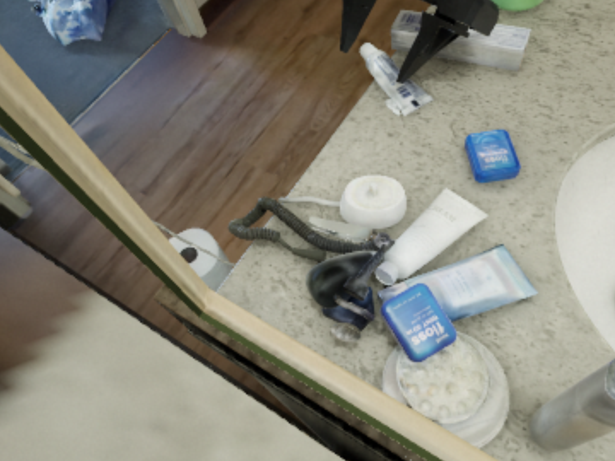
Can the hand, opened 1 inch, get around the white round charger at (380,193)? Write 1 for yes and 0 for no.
0
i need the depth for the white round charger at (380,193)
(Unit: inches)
17.6
